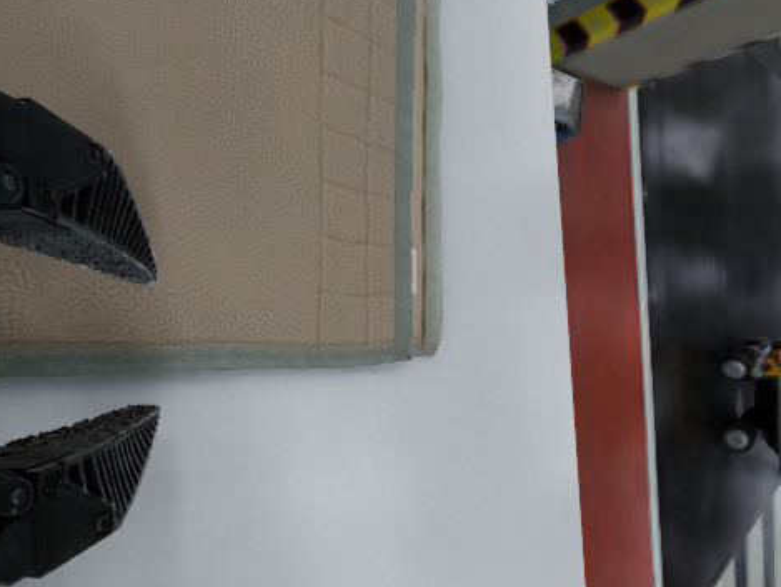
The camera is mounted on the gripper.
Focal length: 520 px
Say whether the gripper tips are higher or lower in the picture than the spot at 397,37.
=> lower
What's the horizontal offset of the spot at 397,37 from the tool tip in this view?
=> 3.6 inches to the right
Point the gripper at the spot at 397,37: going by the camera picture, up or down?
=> up
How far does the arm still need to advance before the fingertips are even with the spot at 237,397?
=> 2.5 inches
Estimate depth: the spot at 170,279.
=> 8.9 inches
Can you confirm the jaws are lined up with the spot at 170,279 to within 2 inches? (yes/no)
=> yes
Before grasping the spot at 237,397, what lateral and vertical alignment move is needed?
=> 0.5 inches to the right, 1.0 inches down
